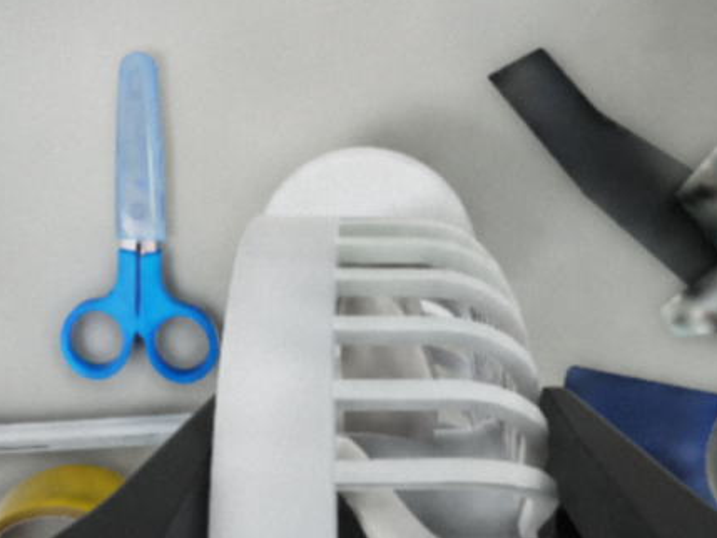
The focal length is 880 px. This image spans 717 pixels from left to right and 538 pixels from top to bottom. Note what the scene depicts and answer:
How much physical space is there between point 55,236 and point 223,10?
0.106 meters

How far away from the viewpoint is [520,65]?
307mm

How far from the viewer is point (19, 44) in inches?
12.15

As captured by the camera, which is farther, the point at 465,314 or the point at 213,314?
the point at 213,314

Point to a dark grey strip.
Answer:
[650, 203]

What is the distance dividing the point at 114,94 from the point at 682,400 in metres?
0.242

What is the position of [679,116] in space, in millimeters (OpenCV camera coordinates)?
(112, -54, 315)

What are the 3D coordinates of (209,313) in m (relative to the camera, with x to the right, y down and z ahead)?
(-0.058, 0.017, 0.338)

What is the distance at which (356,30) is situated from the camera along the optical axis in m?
0.307

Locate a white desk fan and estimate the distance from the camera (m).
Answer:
(328,482), 0.089 m

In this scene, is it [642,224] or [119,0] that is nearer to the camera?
[119,0]

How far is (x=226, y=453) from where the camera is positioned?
9.0 centimetres

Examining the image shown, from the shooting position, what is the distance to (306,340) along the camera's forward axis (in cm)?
9.9

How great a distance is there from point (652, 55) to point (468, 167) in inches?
2.87

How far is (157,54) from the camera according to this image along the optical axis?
309 millimetres

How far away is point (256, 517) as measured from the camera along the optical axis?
0.087 metres

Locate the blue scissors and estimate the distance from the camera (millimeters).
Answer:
(121, 304), 330 millimeters

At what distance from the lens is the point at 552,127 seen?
0.314 meters

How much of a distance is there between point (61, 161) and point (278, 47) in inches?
3.60

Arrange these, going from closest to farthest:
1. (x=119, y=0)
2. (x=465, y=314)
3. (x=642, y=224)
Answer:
1. (x=465, y=314)
2. (x=119, y=0)
3. (x=642, y=224)
